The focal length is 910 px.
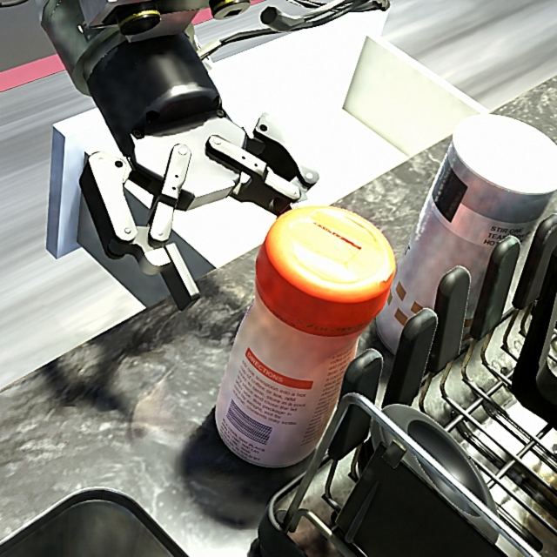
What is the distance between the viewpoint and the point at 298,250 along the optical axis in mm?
482

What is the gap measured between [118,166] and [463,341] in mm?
284

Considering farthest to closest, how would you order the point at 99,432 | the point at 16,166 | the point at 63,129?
the point at 16,166, the point at 63,129, the point at 99,432

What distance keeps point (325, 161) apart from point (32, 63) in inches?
53.57

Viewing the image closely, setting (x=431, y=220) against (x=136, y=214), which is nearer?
(x=431, y=220)

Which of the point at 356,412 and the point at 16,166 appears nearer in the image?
the point at 356,412

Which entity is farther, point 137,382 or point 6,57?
point 6,57

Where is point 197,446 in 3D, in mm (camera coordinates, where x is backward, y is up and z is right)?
(-590, -108, -53)

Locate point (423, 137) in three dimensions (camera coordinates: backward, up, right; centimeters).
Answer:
(-113.9, 17.7, 18.1)

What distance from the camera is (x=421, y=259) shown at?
62.3 cm

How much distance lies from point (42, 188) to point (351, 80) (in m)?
0.988

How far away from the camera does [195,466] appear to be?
57.9 cm

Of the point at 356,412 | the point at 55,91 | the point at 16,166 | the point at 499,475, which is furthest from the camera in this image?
the point at 55,91

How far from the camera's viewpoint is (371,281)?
47.6 cm

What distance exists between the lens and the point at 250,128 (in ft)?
1.973

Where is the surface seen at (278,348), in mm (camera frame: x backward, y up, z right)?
(-509, -39, 0)

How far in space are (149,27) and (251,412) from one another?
0.232 metres

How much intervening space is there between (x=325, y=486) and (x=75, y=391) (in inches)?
7.50

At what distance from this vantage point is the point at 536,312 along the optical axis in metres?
0.534

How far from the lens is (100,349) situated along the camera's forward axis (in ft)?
2.055

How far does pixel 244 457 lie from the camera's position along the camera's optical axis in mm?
581

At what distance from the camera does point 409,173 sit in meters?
0.838

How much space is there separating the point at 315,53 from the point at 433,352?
0.625 metres
